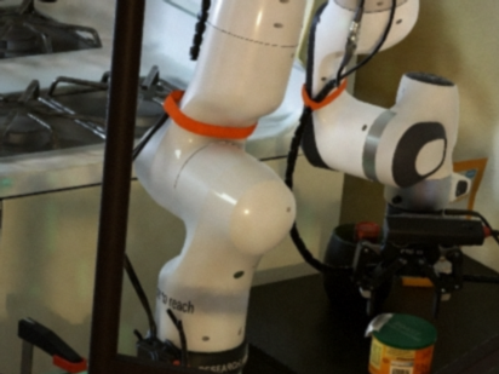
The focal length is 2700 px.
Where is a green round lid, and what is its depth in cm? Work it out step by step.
Location: (422, 338)
Edge pixels: (372, 331), (437, 331)
Apparent size = 437 - 372 = 65 px
Physical size ~ 9.1 cm
Distance from the camera = focal length * physical size / apparent size = 2700 * 9.1 / 65 = 378.0 cm
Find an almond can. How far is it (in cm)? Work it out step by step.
Location: (386, 367)
Edge pixels: (370, 346), (432, 354)
Apparent size = sqrt((432 - 370)**2 + (354 - 346)**2) = 63 px
Physical size ~ 8.4 cm
Distance from the camera = focal length * physical size / apparent size = 2700 * 8.4 / 63 = 360.0 cm
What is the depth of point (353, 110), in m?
3.507
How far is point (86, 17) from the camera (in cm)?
441.6
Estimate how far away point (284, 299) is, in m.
3.884
